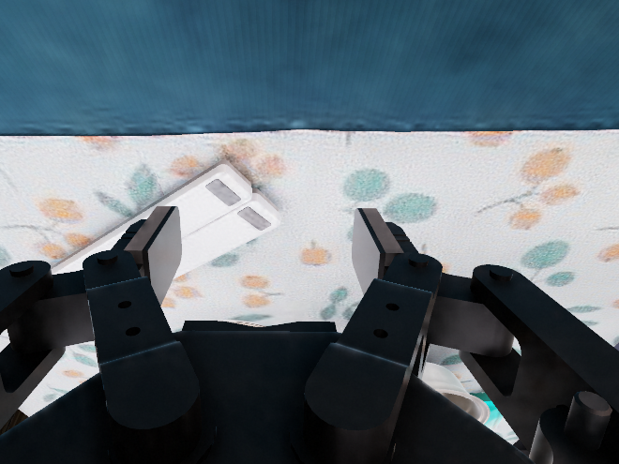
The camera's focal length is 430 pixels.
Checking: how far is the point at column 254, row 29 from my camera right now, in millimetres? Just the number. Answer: 203
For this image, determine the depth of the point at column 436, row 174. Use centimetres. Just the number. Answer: 28.0
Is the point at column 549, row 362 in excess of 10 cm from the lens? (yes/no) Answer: No.
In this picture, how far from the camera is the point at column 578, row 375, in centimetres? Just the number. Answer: 7.9
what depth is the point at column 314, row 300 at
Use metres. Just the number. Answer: 0.389
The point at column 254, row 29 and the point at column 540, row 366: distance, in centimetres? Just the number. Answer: 18.4
